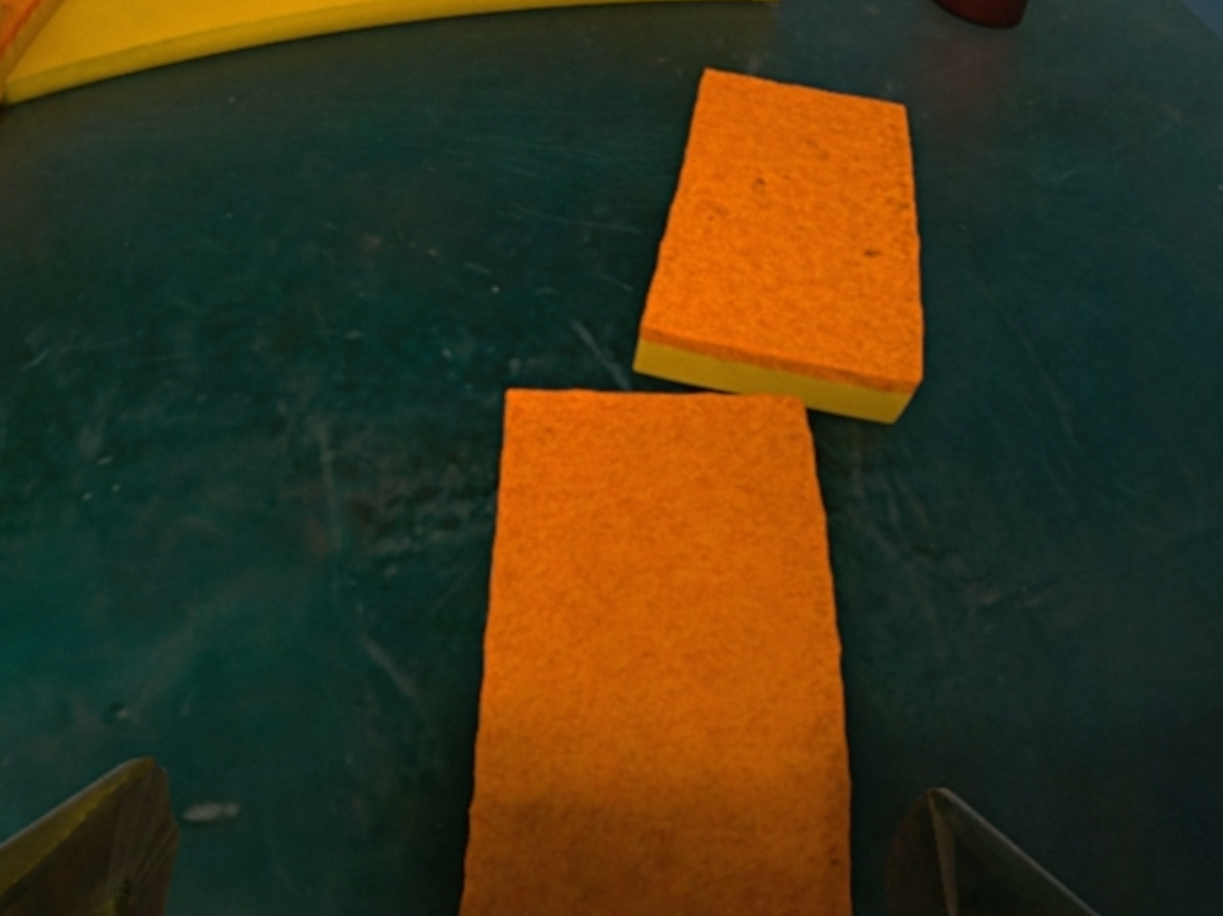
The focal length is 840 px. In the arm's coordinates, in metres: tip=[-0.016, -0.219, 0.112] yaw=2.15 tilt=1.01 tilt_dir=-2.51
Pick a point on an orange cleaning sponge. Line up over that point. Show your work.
Orange cleaning sponge: pixel (732, 742)
Spot straight below the gripper: (543, 867)
Error right in the image ≈ 0.031 m
Error up in the image ≈ 0.022 m
Image right, in the arm's axes = (cos(yaw), sin(yaw)) = (cos(2.15), sin(2.15)) = (-0.547, 0.837)
Image up, in the arm's axes = (-sin(yaw), cos(yaw)) = (-0.837, -0.547)
Move = error right * image right + error up * image up = 0.031 * (-0.547, 0.837) + 0.022 * (-0.837, -0.547) = (-0.035, 0.014) m
New position = tip + move = (-0.016, -0.219) + (-0.035, 0.014) = (-0.051, -0.205) m
Distance to move = sqrt((-0.035)^2 + 0.014^2) = 0.038 m
Lined up before moving (within 0.02 m)? 0.038 >= 0.02, so no
